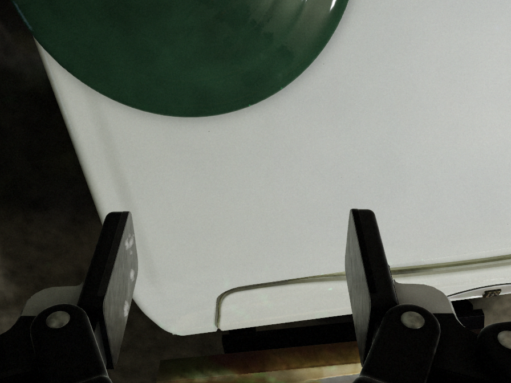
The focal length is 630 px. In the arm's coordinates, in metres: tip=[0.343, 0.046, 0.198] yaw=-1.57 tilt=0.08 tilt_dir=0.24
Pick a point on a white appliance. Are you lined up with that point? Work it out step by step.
White appliance: pixel (305, 299)
Where the gripper would land: (257, 0)
Error right in the picture ≈ 0.046 m
Error up in the picture ≈ -0.287 m
Picture right, in the arm's axes = (cos(yaw), sin(yaw)) = (cos(-1.57), sin(-1.57)) = (0.001, -1.000)
Picture up, in the arm's axes = (-sin(yaw), cos(yaw)) = (1.000, 0.001)
Move = error right × picture right + error up × picture up = 0.046 × (0.001, -1.000) + (-0.287) × (1.000, 0.001) = (-0.287, -0.046) m
New position = tip + move = (0.343, 0.046) + (-0.287, -0.046) = (0.056, 0.000) m
Length of the move = √((-0.287)² + (-0.046)²) = 0.291 m
Lined up (within 0.02 m)? 0.291 ≥ 0.02, so no
